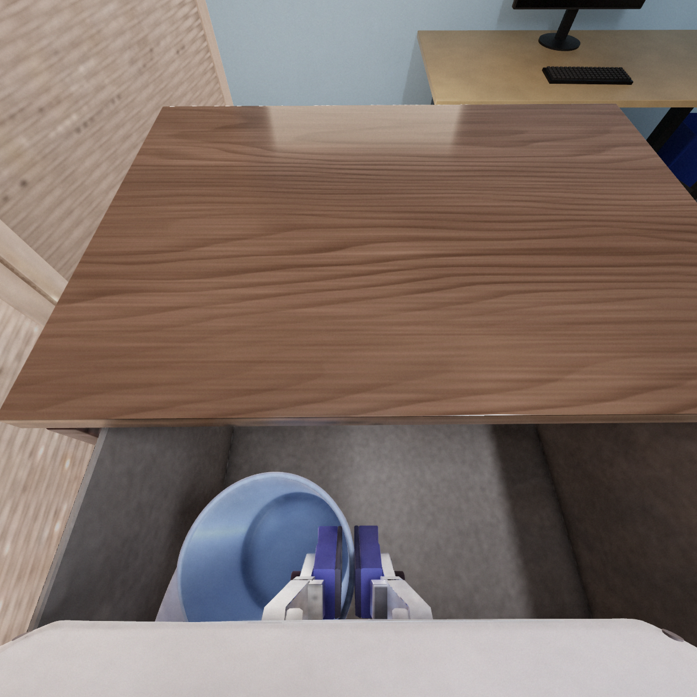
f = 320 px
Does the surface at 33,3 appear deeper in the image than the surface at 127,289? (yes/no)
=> yes
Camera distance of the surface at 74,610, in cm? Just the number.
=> 15.8
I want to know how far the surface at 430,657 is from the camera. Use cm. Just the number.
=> 8.7
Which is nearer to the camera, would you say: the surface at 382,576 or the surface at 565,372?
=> surface at 382,576
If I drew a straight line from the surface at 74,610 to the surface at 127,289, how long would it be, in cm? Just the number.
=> 16.8
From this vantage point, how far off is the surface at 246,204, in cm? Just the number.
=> 23.6
